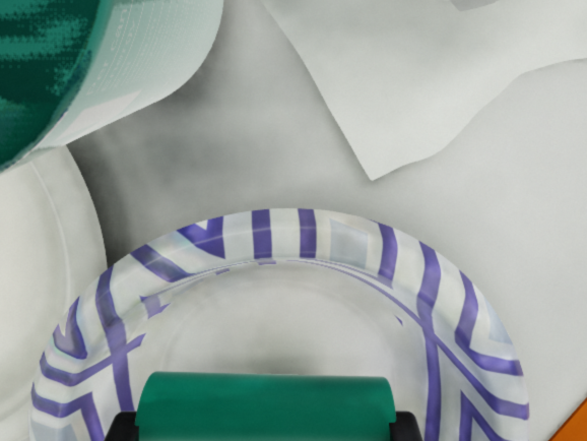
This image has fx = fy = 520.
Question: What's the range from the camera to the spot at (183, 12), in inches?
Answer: Around 3.5 inches.

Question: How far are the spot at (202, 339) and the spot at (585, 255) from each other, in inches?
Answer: Around 5.2 inches.

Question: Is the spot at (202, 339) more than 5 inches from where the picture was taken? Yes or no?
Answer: Yes.

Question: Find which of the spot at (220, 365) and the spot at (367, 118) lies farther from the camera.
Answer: The spot at (220, 365).

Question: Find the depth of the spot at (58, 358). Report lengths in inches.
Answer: Around 5.5 inches.

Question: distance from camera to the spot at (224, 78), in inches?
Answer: Around 6.1 inches.

